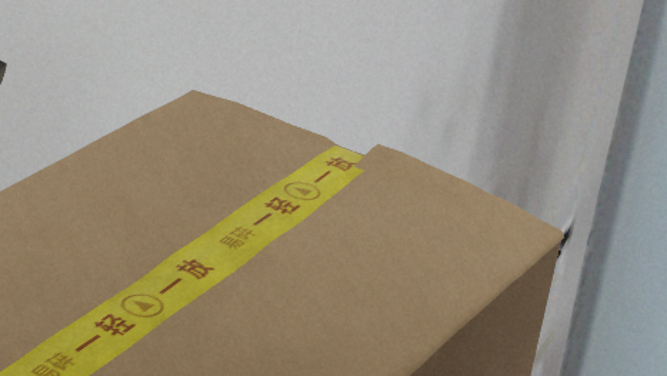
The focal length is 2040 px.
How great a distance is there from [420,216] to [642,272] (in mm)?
1013

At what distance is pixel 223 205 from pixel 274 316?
0.226 feet

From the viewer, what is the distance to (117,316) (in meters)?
0.60

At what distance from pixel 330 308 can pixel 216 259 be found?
0.04 meters

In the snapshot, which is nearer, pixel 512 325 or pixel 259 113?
pixel 512 325

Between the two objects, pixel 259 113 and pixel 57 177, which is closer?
pixel 57 177

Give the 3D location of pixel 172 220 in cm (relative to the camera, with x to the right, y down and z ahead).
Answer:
(-5.1, 1.0, 65.7)

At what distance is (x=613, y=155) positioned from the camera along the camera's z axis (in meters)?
1.68

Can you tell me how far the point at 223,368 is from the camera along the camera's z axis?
58.4 centimetres

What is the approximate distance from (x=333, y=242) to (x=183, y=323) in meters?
0.08

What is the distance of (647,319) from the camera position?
1.69m

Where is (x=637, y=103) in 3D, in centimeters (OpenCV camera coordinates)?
(24.6, -6.8, 163.7)

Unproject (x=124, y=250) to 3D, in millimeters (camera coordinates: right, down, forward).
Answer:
(-64, 19, 636)

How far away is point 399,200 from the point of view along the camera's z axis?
2.287ft

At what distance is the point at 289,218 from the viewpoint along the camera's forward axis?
2.198 feet

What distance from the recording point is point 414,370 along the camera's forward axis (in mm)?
606

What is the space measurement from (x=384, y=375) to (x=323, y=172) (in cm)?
12.6

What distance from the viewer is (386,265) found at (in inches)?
25.78

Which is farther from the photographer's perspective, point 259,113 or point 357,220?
point 259,113

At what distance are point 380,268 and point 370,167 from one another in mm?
69

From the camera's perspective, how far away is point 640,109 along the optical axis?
1.64 m
